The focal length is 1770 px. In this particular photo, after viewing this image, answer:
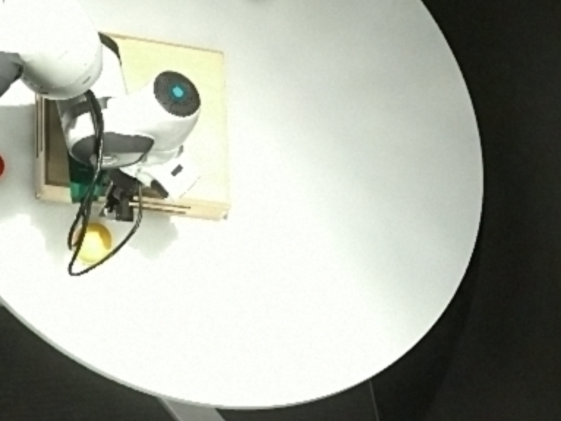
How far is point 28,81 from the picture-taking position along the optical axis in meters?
2.090

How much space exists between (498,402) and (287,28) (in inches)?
30.98

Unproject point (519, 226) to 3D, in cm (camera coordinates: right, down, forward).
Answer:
(42.5, 2.9, 314.9)

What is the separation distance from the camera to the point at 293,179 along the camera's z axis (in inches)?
114.05

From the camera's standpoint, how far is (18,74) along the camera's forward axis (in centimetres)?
200.0

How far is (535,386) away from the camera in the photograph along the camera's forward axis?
3.105 meters

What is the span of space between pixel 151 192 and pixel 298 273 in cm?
28.1

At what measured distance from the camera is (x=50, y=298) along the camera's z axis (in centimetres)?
263.7

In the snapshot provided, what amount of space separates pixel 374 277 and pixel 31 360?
83.1cm

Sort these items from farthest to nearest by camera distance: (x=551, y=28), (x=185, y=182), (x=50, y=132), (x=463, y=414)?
(x=463, y=414), (x=551, y=28), (x=50, y=132), (x=185, y=182)

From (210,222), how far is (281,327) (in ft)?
0.664

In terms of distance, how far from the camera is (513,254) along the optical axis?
10.389ft

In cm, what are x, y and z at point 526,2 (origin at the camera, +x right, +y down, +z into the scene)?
(43.3, -36.6, 312.2)

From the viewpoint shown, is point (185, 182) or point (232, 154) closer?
point (185, 182)

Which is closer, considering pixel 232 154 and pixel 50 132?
pixel 50 132

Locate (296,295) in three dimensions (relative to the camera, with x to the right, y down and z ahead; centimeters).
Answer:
(2.6, 13.5, 280.9)

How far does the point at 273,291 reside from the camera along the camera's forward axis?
9.171ft

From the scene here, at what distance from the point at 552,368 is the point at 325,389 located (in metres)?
0.497

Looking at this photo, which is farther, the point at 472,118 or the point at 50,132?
the point at 472,118

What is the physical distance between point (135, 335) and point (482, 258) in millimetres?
843

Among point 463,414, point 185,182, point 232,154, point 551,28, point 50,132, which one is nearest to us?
point 185,182

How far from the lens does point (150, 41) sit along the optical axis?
9.288 ft

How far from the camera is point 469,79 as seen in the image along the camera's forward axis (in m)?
3.298
